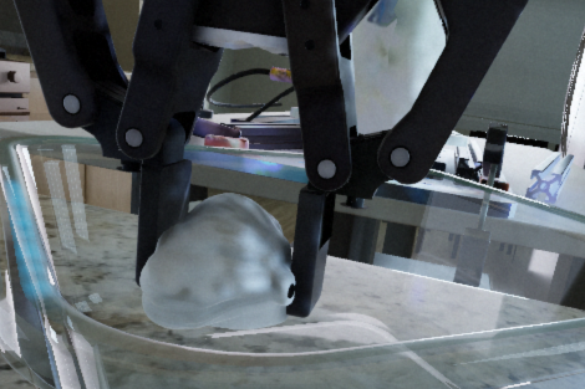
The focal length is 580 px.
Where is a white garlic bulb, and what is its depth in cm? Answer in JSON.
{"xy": [207, 260], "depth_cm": 15.3}
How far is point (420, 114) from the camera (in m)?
0.142
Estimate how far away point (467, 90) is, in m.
0.139
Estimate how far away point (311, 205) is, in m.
0.156
